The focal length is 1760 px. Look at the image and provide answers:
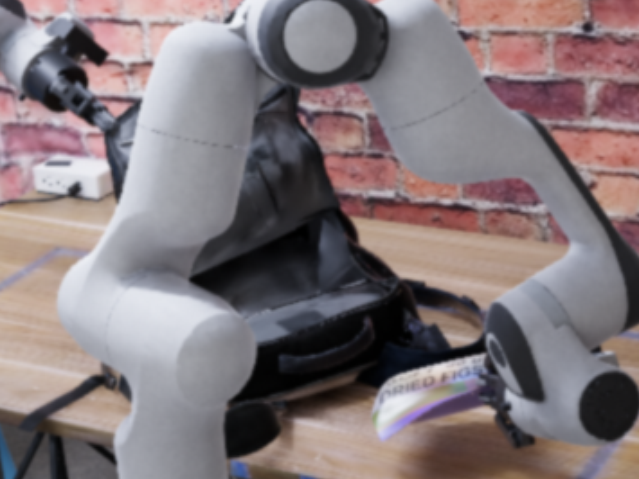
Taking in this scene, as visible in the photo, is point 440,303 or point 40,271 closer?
point 440,303

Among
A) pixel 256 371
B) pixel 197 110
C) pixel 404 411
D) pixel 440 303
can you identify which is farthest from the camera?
pixel 440 303

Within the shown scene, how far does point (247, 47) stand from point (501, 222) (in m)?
1.129

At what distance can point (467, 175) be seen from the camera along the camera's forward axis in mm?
1708

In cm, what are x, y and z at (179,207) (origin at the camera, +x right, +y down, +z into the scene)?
(-13.2, -3.0, 165.0)

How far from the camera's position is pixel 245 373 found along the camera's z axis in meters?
1.650

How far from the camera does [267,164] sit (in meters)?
2.365

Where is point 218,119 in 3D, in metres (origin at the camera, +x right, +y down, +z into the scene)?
(-0.094, -0.112, 1.643)

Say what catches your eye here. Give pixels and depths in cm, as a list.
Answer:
- white power outlet box (80, 175): 300.3 cm
- snack packet (396, 395): 207.2 cm

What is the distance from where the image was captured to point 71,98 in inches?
93.27

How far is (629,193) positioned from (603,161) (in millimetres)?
61

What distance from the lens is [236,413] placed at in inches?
83.33

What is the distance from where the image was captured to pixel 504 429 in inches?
78.48

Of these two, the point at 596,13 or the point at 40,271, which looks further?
the point at 40,271

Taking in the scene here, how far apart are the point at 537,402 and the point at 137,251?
43.3 centimetres

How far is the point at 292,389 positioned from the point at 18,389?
15.83 inches

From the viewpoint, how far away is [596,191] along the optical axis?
264.0 centimetres

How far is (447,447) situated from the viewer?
2136 mm
